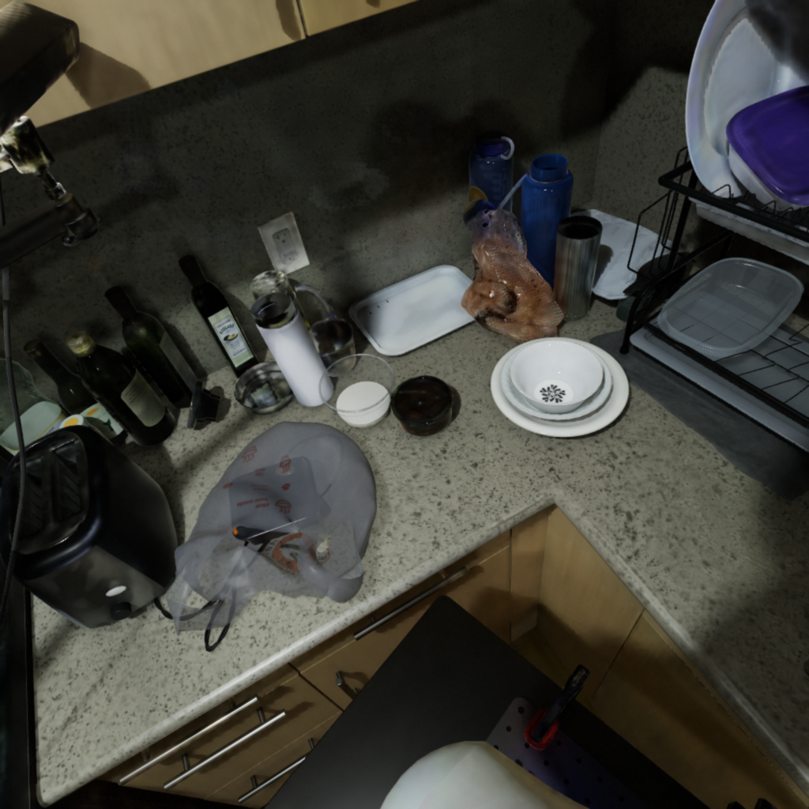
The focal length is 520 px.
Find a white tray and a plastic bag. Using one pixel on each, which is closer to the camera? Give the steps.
White tray: at (420, 316), depth ≈ 111.4 cm
Plastic bag: at (341, 492), depth ≈ 77.5 cm
Depths: 77.5 < 111.4
Closer: plastic bag
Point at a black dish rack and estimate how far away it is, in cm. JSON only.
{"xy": [773, 389], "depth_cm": 82.4}
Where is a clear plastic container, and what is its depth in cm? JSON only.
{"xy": [746, 283], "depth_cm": 93.3}
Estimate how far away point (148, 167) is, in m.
0.81
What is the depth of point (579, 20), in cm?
98.2
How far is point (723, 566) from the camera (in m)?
0.70
